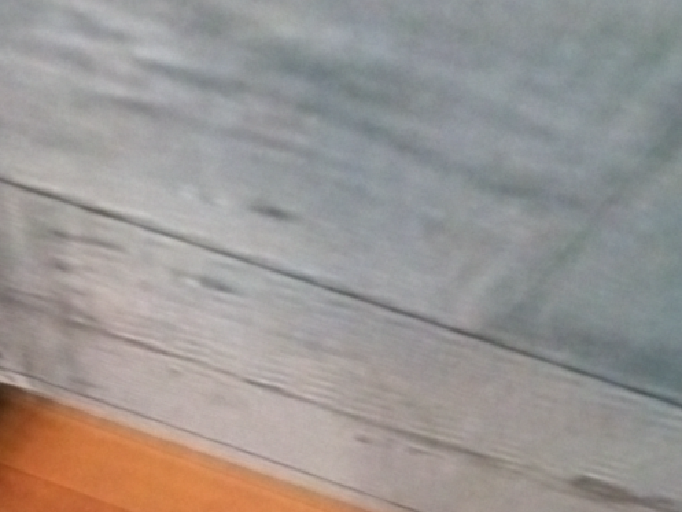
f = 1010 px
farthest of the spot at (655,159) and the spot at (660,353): The spot at (660,353)
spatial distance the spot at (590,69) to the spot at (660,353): 5.5 centimeters
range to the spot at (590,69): 9.0 centimeters
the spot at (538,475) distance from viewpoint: 19.0 centimeters
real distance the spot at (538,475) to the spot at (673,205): 9.7 centimeters
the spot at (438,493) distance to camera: 22.1 centimeters
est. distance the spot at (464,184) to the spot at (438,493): 12.4 centimeters
